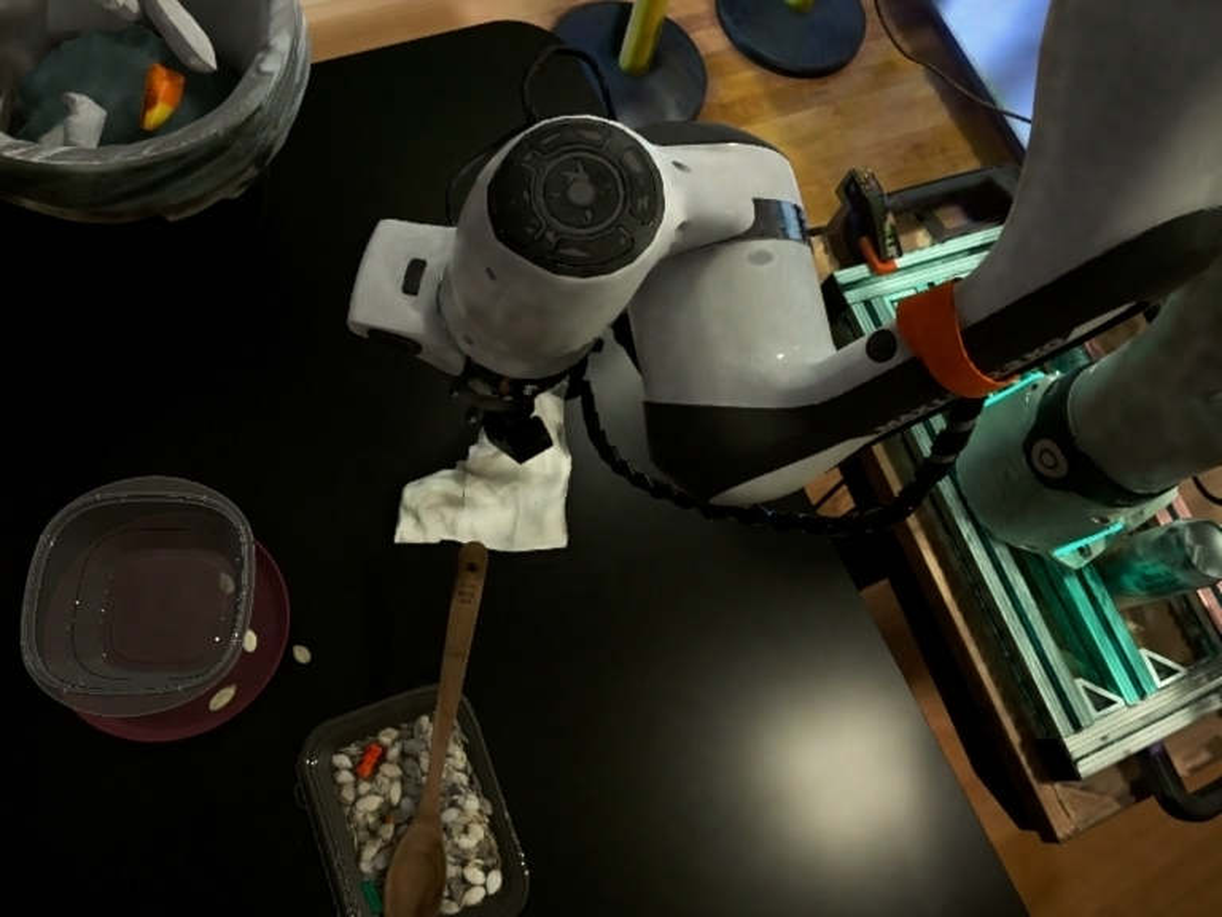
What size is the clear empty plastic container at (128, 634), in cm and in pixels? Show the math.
Actual size ≈ 18.1 cm
Opposite edges: (137, 477), (137, 716)
Apparent size = 716 − 477 = 239 px
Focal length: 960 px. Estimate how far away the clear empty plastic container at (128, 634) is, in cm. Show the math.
Distance = focal length × actual size ÷ apparent size = 960 × 18.1 ÷ 239 = 72.7 cm
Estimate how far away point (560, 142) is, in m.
0.386
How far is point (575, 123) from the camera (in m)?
0.391
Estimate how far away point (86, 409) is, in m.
0.841
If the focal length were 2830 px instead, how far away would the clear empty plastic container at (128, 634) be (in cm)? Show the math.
Distance = focal length × actual size ÷ apparent size = 2830 × 18.1 ÷ 239 = 214.3 cm
